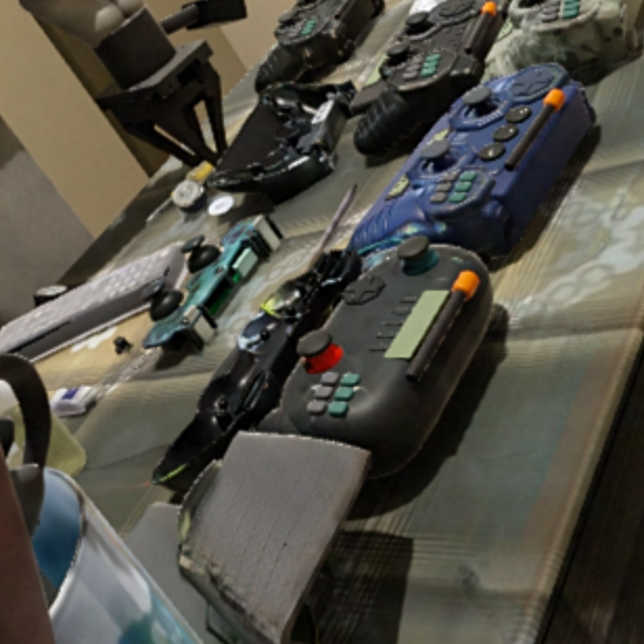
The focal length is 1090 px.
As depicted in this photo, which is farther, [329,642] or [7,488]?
[329,642]

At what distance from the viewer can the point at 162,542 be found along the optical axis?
46.9 cm

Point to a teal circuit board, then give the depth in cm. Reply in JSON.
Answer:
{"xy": [164, 333], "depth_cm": 67.2}

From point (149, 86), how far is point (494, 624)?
56.3 centimetres

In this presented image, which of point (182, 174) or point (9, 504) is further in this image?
point (182, 174)

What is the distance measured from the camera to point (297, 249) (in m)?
0.708

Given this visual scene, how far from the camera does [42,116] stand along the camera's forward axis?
2.656 meters

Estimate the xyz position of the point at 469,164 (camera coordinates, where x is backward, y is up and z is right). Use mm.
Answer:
(-571, 83, 77)

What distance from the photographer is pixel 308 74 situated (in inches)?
39.55

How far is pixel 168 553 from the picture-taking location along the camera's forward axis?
18.26 inches

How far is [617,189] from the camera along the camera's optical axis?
1.821 feet

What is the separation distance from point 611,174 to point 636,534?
8.16 inches

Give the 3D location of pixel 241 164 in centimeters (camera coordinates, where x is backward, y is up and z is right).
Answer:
(-81.9, 11.9, -6.1)

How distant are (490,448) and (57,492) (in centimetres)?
19.6

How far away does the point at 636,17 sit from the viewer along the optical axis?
0.704 metres

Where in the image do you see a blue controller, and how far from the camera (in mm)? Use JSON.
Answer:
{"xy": [498, 174], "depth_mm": 558}

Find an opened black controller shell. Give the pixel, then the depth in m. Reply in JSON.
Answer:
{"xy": [293, 130], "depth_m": 0.865}

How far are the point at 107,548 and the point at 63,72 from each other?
8.515 ft

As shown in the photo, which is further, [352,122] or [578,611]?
[352,122]

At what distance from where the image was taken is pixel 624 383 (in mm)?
445
